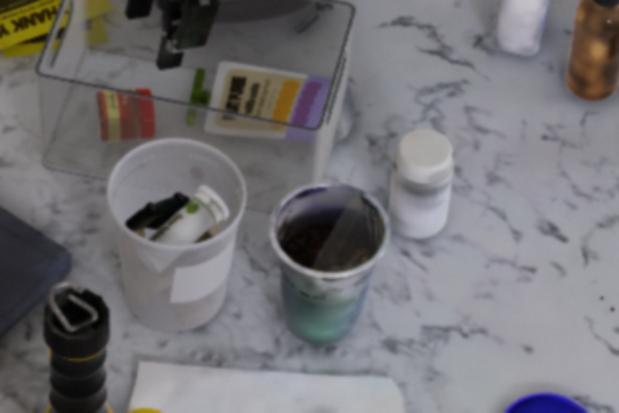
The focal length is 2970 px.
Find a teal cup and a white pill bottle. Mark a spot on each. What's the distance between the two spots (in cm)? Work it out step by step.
Teal cup: at (319, 287), depth ≈ 243.9 cm
White pill bottle: at (413, 212), depth ≈ 257.5 cm
Offset in the image plane ≈ 9.7 cm
Depth offset = 257.5 - 243.9 = 13.6 cm
Total distance = √(offset in the image plane² + depth offset²) = √(9.7² + 13.6²) = 16.7 cm
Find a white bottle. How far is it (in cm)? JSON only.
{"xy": [519, 2], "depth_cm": 269.0}
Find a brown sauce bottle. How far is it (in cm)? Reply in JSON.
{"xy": [615, 11], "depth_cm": 264.1}
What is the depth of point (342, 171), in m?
2.650
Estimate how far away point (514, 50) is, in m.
2.746
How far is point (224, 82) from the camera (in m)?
2.684
